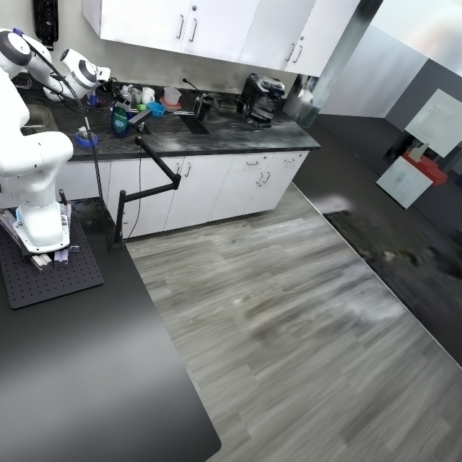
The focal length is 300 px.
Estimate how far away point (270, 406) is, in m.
1.908
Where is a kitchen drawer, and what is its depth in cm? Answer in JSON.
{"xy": [263, 162], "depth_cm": 245.1}
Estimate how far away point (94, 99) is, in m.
1.464
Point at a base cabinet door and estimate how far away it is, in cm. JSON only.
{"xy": [188, 194], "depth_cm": 225.4}
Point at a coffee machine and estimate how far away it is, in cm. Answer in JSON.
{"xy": [260, 99], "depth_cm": 240.1}
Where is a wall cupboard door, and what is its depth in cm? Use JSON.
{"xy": [279, 30], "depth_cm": 194.5}
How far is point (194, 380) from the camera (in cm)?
185.6
